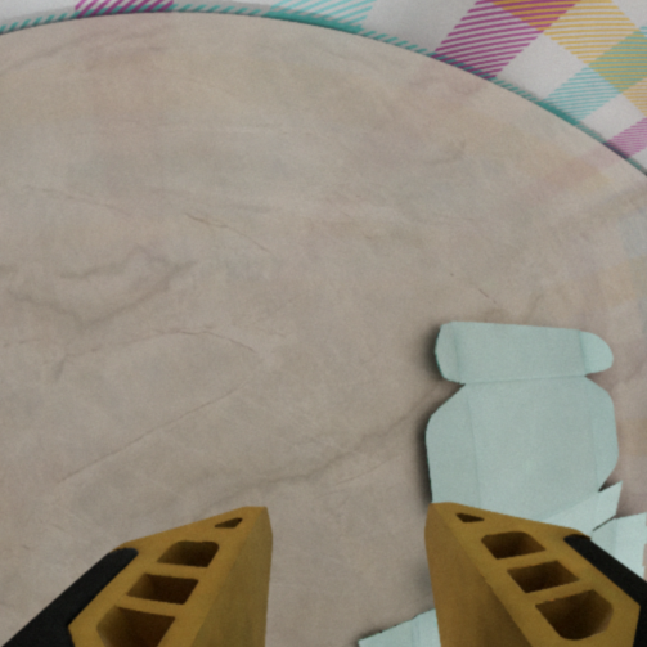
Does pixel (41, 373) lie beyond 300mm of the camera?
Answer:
no
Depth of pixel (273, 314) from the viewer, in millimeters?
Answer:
The camera is 198mm from pixel (273, 314).
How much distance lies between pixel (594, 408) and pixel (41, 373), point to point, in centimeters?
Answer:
38.4cm
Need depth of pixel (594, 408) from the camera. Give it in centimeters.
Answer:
The camera is 26.4cm from pixel (594, 408).
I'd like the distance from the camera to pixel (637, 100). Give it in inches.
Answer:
Roughly 14.1in.
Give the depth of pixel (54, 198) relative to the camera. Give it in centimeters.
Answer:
Estimated at 17.3cm.
